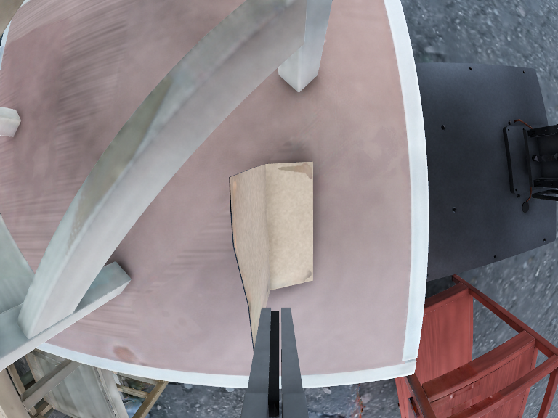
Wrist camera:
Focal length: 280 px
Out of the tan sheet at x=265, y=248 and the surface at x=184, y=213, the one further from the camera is the surface at x=184, y=213.
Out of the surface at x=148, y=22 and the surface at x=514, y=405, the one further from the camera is the surface at x=514, y=405.
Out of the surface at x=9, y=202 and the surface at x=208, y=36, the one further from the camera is the surface at x=9, y=202.
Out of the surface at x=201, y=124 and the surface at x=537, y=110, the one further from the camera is the surface at x=537, y=110.
